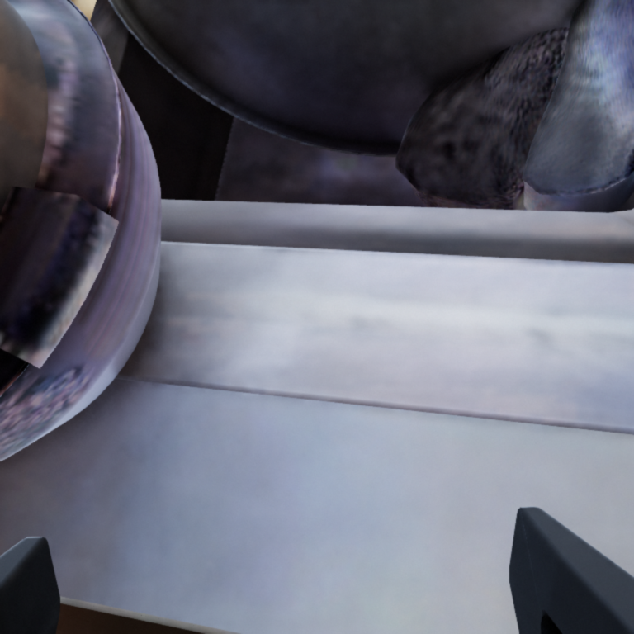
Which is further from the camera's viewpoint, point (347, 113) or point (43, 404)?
point (347, 113)

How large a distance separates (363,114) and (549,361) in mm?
130

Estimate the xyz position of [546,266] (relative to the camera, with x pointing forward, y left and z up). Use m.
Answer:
(0.214, -0.064, 0.014)

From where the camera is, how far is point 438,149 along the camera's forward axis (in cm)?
26.5

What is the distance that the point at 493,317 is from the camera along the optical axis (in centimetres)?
21.3

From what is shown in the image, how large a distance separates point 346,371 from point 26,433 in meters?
0.086

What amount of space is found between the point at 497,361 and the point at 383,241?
0.059 metres

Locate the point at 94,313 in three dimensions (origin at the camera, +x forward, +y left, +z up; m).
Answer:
(0.180, 0.052, 0.001)

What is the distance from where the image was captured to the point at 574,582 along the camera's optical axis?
8.8 cm

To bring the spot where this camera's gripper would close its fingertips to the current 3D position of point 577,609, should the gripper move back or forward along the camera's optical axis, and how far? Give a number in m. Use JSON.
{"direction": "back", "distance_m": 0.026}

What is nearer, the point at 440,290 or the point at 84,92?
the point at 84,92

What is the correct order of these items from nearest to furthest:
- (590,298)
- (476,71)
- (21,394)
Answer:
(21,394) < (590,298) < (476,71)

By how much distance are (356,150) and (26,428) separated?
17.1cm

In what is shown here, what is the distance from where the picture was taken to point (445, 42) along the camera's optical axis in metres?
0.261

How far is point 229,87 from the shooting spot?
296 mm

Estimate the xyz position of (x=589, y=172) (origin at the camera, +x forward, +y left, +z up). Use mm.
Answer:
(250, -89, 47)

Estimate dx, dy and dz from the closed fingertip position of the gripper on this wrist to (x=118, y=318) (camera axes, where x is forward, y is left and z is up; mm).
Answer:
(78, 45, 35)

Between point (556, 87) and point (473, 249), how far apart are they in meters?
0.076

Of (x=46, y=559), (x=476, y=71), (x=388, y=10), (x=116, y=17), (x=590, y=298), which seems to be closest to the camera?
(x=46, y=559)

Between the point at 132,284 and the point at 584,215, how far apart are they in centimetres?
13.5

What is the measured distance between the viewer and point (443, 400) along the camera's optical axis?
0.207m

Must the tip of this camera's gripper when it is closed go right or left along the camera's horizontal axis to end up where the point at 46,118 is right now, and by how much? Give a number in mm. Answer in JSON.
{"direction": "left", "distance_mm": 56}

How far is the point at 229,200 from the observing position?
36.3 cm

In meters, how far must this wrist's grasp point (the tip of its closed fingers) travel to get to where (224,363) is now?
0.118

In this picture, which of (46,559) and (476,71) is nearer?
(46,559)

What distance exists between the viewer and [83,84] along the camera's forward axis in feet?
0.592

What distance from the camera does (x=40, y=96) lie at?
0.560 feet
